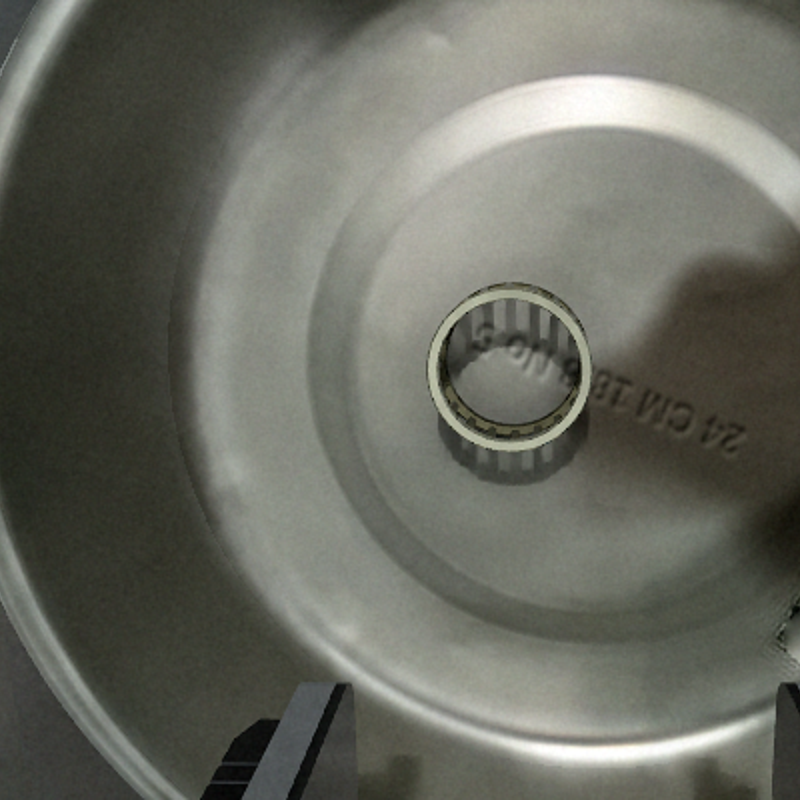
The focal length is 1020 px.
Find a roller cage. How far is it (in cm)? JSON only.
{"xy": [507, 289], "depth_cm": 20.2}
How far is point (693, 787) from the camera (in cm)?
23.3
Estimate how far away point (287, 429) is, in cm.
23.0
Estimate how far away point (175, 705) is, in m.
0.206
